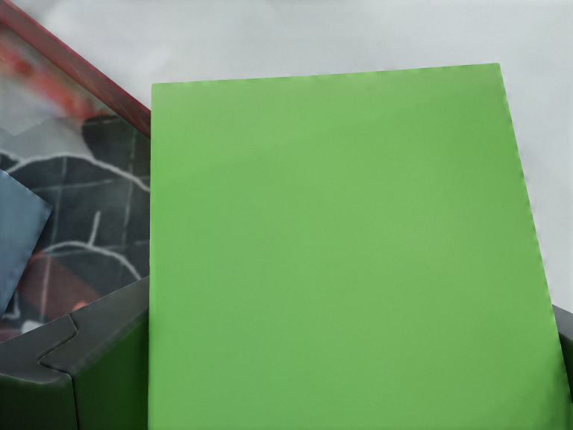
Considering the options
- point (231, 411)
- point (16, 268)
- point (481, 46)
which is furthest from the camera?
point (481, 46)

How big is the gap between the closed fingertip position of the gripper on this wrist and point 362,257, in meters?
0.032

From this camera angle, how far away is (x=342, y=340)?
0.076m

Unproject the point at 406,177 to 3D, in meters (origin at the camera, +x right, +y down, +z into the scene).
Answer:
(0.019, -0.006, 0.084)

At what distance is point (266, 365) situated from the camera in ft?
0.247

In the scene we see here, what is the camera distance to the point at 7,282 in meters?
0.202

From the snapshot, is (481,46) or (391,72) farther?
(481,46)

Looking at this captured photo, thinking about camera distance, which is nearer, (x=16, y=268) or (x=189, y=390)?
(x=189, y=390)

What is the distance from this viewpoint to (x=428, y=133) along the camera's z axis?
86 mm

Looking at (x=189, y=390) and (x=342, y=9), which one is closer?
(x=189, y=390)

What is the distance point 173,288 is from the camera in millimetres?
79

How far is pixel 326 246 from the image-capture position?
0.264 ft

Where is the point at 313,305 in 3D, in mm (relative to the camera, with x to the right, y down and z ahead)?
(4, 14, 78)

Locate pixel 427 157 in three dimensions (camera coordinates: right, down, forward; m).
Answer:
(0.023, -0.009, 0.085)

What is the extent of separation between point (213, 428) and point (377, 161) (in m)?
0.047

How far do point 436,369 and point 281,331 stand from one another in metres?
0.023

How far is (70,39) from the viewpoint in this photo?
23.9cm

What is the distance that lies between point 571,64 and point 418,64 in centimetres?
6.9

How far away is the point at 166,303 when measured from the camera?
7.8 cm

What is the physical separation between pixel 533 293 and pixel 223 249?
47mm

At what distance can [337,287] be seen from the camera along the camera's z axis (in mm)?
79

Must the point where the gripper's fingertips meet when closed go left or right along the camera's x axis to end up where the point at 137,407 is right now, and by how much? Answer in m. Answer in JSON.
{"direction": "left", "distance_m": 0.030}

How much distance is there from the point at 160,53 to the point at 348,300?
193mm

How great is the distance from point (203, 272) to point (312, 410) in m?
0.025

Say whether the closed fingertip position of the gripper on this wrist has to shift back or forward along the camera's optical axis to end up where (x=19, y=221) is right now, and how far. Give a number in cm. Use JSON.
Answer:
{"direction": "forward", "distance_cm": 8.8}

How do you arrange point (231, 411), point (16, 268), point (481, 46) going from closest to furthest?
point (231, 411) → point (16, 268) → point (481, 46)

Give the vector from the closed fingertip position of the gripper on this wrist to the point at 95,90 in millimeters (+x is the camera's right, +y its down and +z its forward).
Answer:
(-88, -69, 110)
